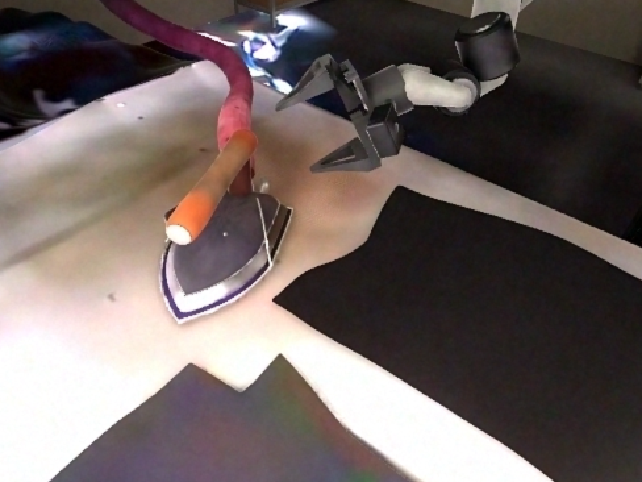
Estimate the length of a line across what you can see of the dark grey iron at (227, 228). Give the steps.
Real size ~ 21.5 cm
Opposite edges: (165, 304), (268, 181)
Size in the image = sqrt((268 - 165)**2 + (304 - 181)**2) = 160 px
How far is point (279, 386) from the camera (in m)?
0.480
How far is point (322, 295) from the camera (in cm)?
57.4
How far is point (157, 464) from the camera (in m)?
0.403
